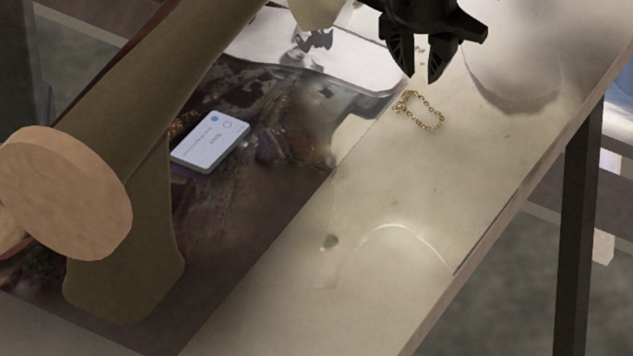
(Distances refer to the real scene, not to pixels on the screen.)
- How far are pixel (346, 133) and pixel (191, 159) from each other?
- 0.18 m
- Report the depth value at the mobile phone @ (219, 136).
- 3.03 m
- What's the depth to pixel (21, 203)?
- 2.73 m
